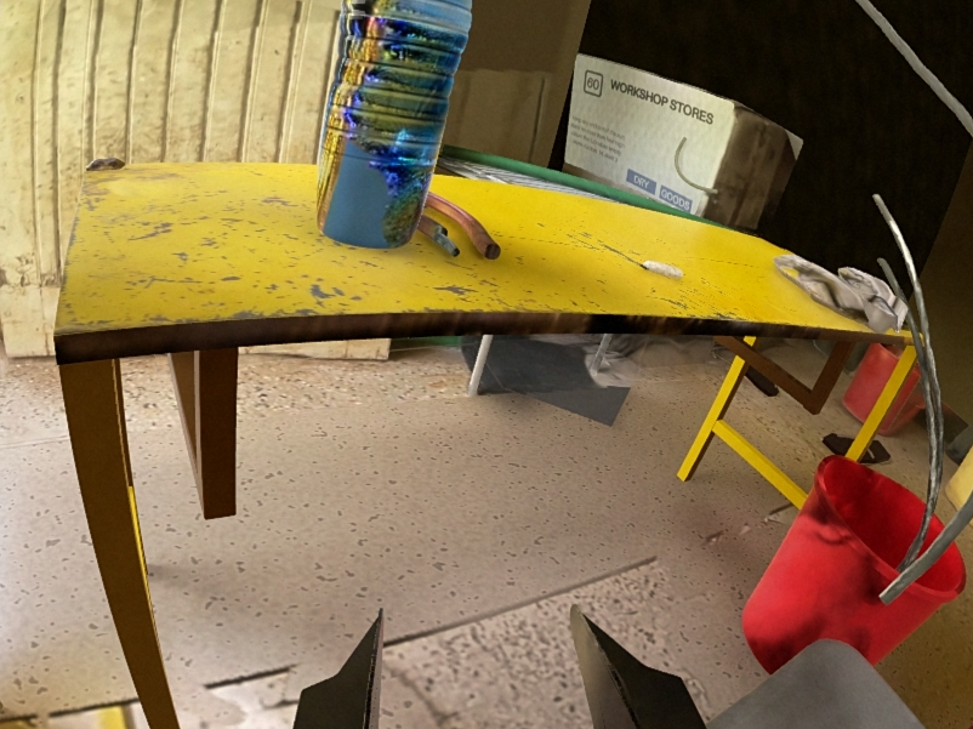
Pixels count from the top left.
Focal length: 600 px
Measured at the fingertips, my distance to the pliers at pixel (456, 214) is 37.9 centimeters.
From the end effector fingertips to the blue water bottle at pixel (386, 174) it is 28.1 centimeters.
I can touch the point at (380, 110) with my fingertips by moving 3.5 centimeters to the left, 15.1 centimeters up and 24.2 centimeters forward.
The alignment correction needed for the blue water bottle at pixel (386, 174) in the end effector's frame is 3.2 centimeters to the left and 11.5 centimeters up.
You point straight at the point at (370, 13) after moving 3.9 centimeters to the left and 20.7 centimeters up.
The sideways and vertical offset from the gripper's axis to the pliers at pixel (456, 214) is 1.6 centimeters to the right and 9.4 centimeters up.
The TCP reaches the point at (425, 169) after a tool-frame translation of 0.9 centimeters to the left, 11.9 centimeters up and 26.8 centimeters forward.
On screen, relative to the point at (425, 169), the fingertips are lower.
